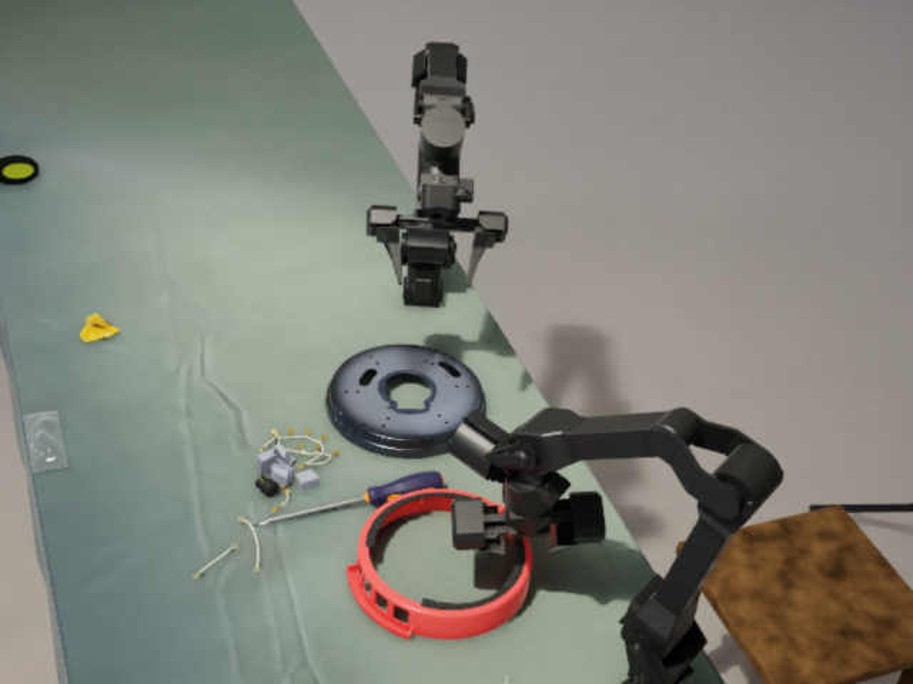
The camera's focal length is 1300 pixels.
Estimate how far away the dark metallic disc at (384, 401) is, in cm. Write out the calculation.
Physical size ≈ 23.7 cm
Edge pixels: (325, 401), (486, 401)
Size in pixels = 486 − 325 = 161 px
Distance = focal length × physical size ÷ size in pixels = 1300 × 23.7 ÷ 161 = 191.4 cm
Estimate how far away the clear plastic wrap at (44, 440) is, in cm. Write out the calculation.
Physical size ≈ 4.8 cm
Edge pixels: (27, 444), (62, 438)
Size in pixels = √((62 − 27)² + (444 − 438)²) = 36 px
Distance = focal length × physical size ÷ size in pixels = 1300 × 4.8 ÷ 36 = 173.3 cm
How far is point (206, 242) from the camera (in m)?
2.241
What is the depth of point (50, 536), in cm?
167.4
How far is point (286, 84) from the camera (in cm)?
273.9
